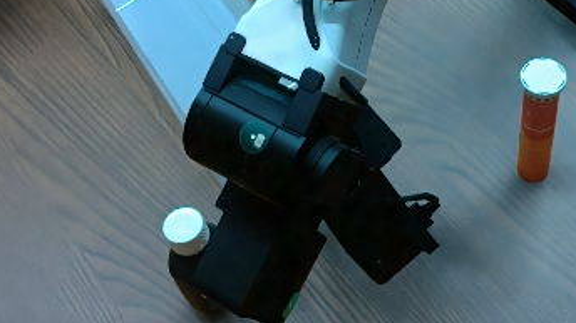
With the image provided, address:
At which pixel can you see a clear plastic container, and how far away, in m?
(181, 0), 0.772 m

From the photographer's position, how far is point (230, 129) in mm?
470

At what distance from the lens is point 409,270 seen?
74.2cm

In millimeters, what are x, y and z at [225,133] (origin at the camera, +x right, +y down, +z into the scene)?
(-31, -15, 471)

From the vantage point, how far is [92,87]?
897 mm

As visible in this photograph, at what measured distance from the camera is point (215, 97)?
476 millimetres

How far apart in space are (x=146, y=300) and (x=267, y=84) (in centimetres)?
34.2

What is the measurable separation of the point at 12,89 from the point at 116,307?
0.876 ft

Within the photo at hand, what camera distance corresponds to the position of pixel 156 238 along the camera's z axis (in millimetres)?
798

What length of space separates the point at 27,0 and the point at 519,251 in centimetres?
57.0

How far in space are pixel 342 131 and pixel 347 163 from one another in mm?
20

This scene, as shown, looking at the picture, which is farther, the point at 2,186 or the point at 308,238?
the point at 2,186

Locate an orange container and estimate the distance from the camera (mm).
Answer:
(534,171), 746 mm

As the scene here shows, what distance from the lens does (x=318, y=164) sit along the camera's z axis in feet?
1.514

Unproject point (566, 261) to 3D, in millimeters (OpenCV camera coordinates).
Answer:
(225, 82, 722)

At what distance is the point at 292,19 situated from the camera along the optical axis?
0.461 m

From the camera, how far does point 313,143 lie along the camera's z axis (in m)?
0.463
